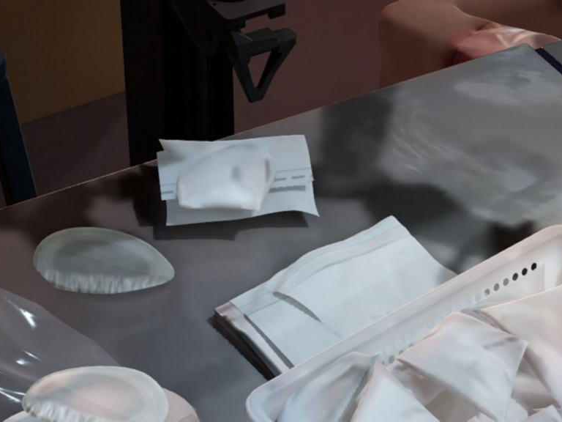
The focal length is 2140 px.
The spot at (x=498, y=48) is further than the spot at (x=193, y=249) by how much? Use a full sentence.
The depth of the spot at (x=498, y=48) exceeds that of the spot at (x=193, y=249) by 1.4 feet.
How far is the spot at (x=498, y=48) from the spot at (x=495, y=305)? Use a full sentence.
The spot at (x=495, y=305) lies at a distance from the spot at (x=498, y=48) of about 2.4 feet.
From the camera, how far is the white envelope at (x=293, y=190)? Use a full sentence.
The white envelope at (x=293, y=190) lies at roughly 7.1 feet from the camera.
